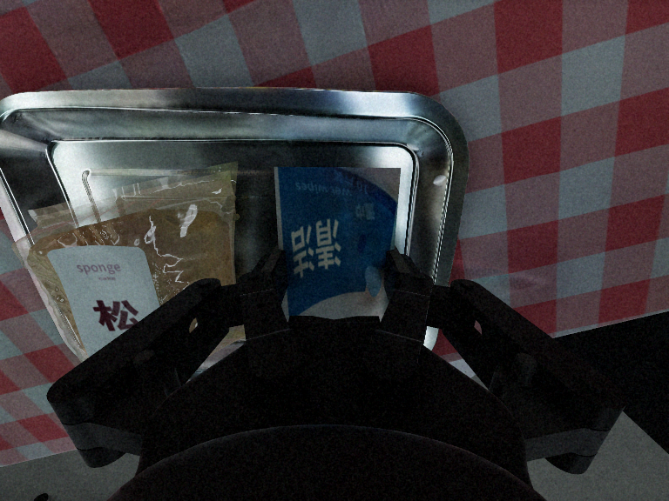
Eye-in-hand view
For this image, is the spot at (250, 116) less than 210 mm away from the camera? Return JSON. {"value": true}
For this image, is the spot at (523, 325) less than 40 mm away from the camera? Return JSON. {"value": false}
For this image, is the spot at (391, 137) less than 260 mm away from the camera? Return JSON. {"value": true}
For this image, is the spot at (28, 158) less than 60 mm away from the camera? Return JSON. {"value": false}
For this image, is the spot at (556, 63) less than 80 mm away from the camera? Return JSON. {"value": false}
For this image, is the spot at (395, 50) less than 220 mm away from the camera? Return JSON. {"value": true}
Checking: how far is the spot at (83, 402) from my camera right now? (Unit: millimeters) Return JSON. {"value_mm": 61}
